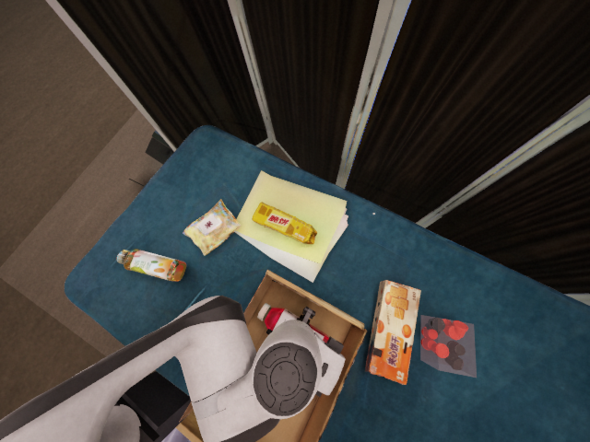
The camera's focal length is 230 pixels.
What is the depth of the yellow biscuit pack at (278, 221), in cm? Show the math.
True size: about 18.7 cm
Edges: (255, 211), (315, 237)
Apparent size = sqrt((315 - 255)^2 + (237 - 211)^2) = 65 px
Distance from the camera = focal length * true size / apparent size = 230 * 18.7 / 65 = 66.2 cm
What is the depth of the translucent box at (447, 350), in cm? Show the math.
True size: about 10.9 cm
Edges: (444, 371), (453, 320)
Apparent size = sqrt((453 - 444)^2 + (371 - 320)^2) = 52 px
Distance from the camera = focal length * true size / apparent size = 230 * 10.9 / 52 = 48.2 cm
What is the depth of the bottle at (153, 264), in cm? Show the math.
True size: about 18.7 cm
Edges: (118, 255), (184, 272)
Apparent size = sqrt((184 - 118)^2 + (272 - 255)^2) = 68 px
Distance from the camera = focal length * true size / apparent size = 230 * 18.7 / 68 = 63.2 cm
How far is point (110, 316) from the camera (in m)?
0.658
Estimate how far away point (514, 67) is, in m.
0.533
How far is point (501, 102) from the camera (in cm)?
60.5
